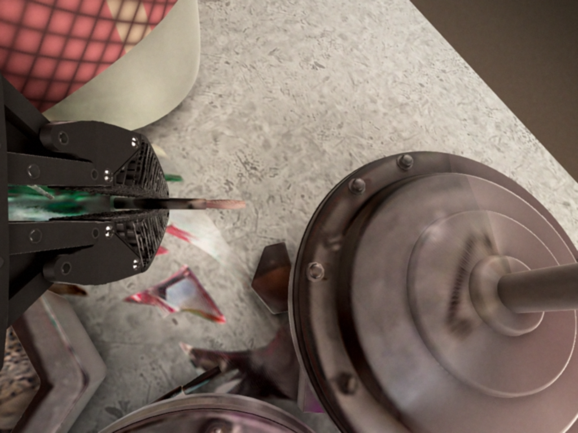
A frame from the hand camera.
Distance of the spot at pixel 562,409 from the lens? Roughly is fine. It's about 6 inches away.
Check which of the spot at pixel 292,407 and the spot at pixel 497,356 is farther from the camera. The more distant is the spot at pixel 292,407.
Compare the depth of the spot at pixel 202,318 and the spot at pixel 137,141. Which is farther? The spot at pixel 202,318 sits farther back.
Is the spot at pixel 263,128 at less than 7 inches from the camera? no
Please compute the straight-line distance between the spot at pixel 292,407 and the spot at pixel 497,356. Roughly is fine. About 5 inches, straight-line.
